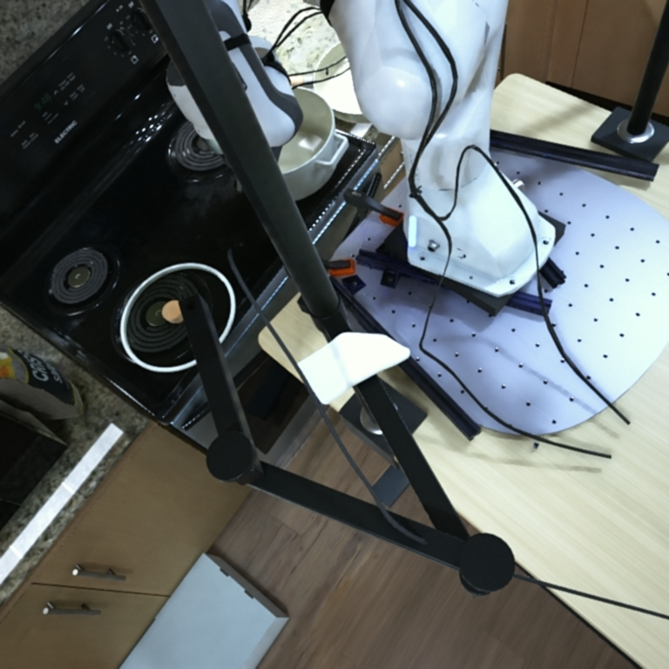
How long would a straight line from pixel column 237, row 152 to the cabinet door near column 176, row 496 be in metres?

1.31 meters.

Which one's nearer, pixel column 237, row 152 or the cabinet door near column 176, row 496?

Pixel column 237, row 152.

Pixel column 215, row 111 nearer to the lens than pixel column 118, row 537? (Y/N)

Y.

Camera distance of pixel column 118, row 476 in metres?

1.27 meters.

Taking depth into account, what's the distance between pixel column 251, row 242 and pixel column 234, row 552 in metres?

1.10 meters.

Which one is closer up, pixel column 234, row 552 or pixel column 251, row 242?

Pixel column 251, row 242.

